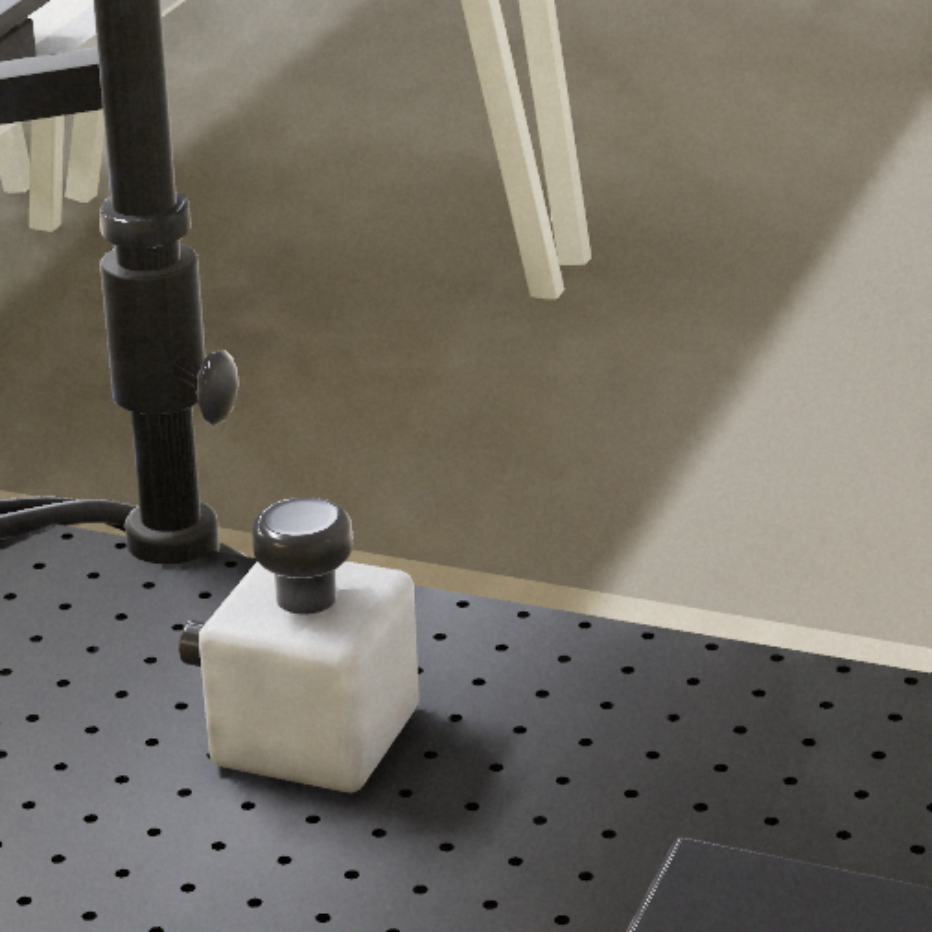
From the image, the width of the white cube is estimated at ten centimetres.
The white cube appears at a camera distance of one hundred fifteen centimetres.
